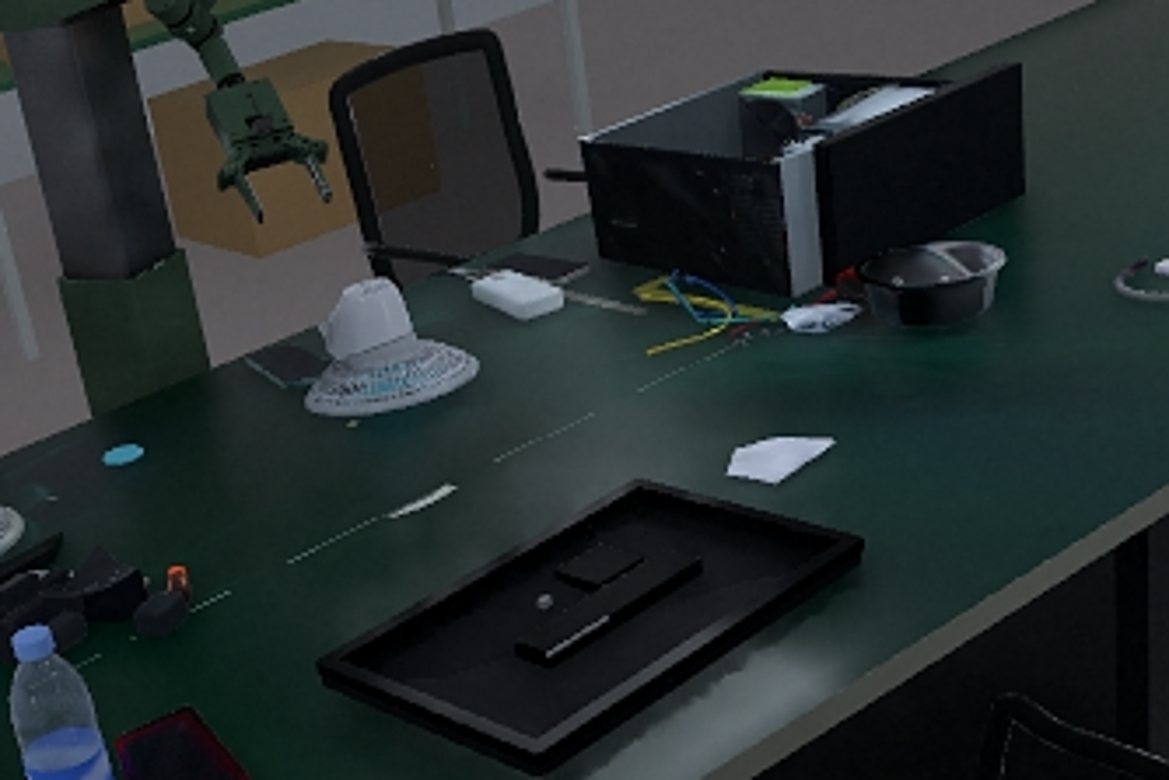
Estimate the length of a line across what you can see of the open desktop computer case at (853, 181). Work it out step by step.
Actual size ~ 59.9 cm
Edges: (588, 189), (1025, 176)
Size in the image = sqrt((1025 - 588)**2 + (189 - 176)**2) = 437 px
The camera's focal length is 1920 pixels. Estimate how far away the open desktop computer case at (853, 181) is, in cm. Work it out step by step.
Depth = focal length * actual size / size in the image = 1920 * 59.9 / 437 = 263.2 cm
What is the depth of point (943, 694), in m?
2.965
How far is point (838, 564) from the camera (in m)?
1.784
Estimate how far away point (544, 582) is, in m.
1.888
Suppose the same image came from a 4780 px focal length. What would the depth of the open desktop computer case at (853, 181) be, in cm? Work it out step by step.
Depth = focal length * actual size / size in the image = 4780 * 59.9 / 437 = 655.2 cm
